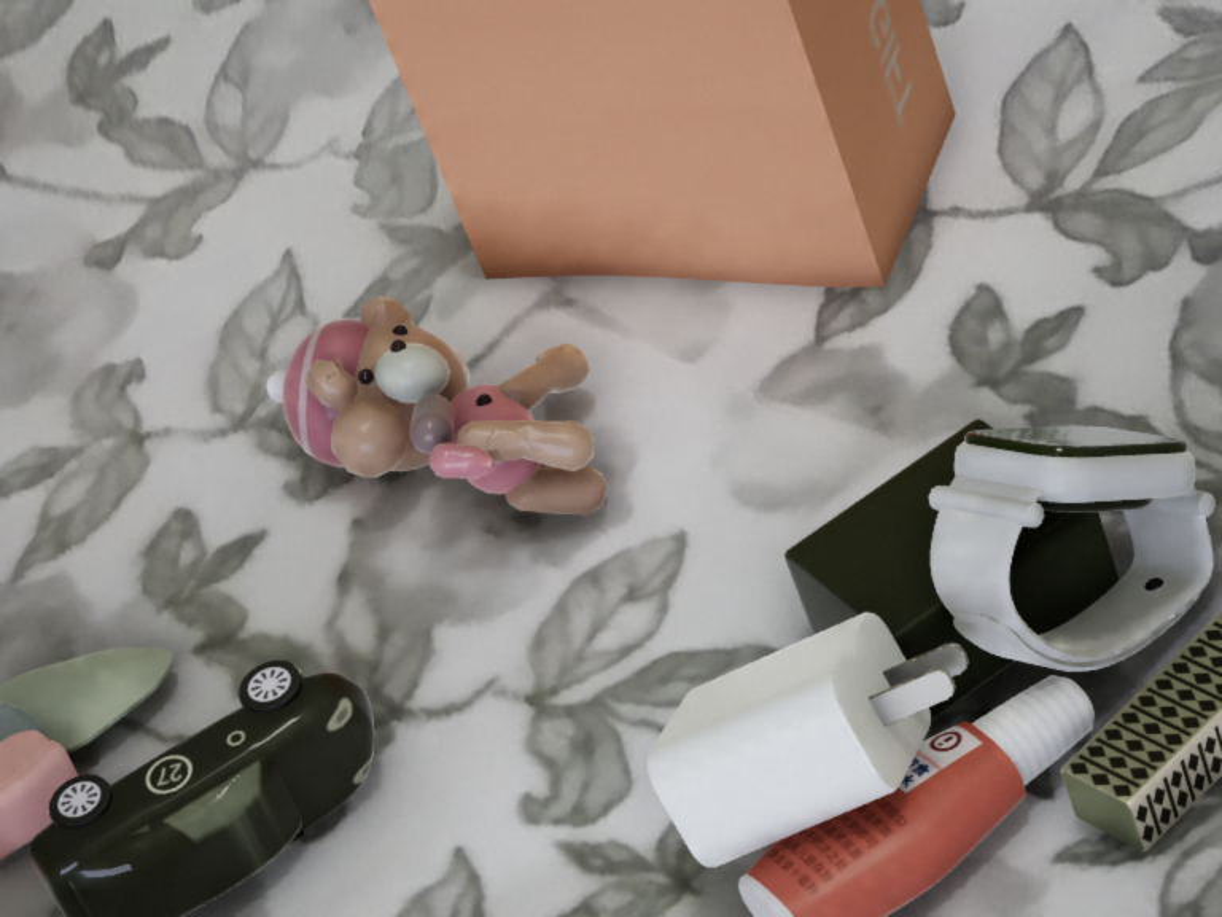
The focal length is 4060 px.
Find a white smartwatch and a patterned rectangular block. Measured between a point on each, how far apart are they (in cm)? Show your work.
White smartwatch: pixel (971, 546), depth ≈ 77.8 cm
Patterned rectangular block: pixel (1106, 792), depth ≈ 76.1 cm
Offset in the image plane ≈ 5.1 cm
Depth offset = 77.8 - 76.1 = 1.7 cm
Total distance = √(offset in the image plane² + depth offset²) = √(5.1² + 1.7²) = 5.4 cm
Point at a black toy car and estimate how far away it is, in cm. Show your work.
Pixel: (124, 833)
Opposite edges: (49, 895), (369, 702)
Span in the image = √((369 - 49)² + (895 - 702)²) = 374 px
True span ≈ 7.6 cm
Distance = focal length · true span / span in the image = 4060 · 7.6 / 374 = 82.5 cm
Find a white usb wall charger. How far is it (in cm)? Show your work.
Pixel: (829, 710)
Opposite edges: (660, 799), (968, 661)
Span in the image = √((968 - 660)² + (799 - 661)²) = 338 px
True span ≈ 6.4 cm
Distance = focal length · true span / span in the image = 4060 · 6.4 / 338 = 76.9 cm
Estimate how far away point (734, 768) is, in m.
0.77
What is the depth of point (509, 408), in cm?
87.9
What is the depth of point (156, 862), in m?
0.81
